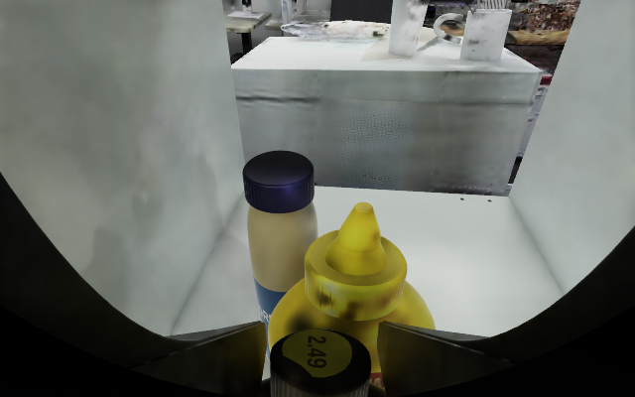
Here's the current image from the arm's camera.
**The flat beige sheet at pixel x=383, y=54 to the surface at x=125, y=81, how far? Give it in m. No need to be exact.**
Around 0.54 metres.

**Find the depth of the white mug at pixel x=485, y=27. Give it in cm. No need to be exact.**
Close to 57 centimetres.

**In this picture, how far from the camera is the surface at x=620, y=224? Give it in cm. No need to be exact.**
Close to 26 centimetres.

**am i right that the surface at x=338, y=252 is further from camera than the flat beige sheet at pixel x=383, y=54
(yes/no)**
no

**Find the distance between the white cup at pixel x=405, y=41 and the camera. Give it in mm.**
I'd say 633 millimetres.

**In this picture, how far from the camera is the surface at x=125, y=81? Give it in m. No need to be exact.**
It's 0.22 metres away.

